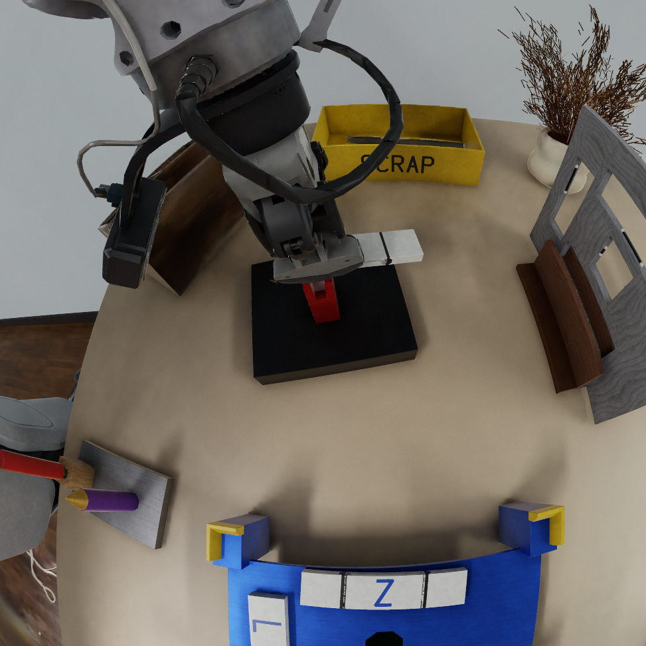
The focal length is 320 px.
Which sits closer to the camera, the rack at [576, 351] or the dried brown sprigs at [547, 145], in this frame?
Answer:
the rack
Less than 5 inches between the lens and the panel at [629, 311]? Answer yes or no.
Answer:
no
Which has the larger depth value, the point at [265, 154] or the point at [45, 441]?
Answer:
the point at [45, 441]
From where the camera stands, is the point at [354, 137] or the point at [257, 85] closer?
Answer:
the point at [257, 85]
The point at [279, 242] vs the point at [381, 347], which is nearer the lens?
Answer:
the point at [279, 242]
How far does the camera sit from the point at [281, 277] in inches?
Answer:
8.1 inches
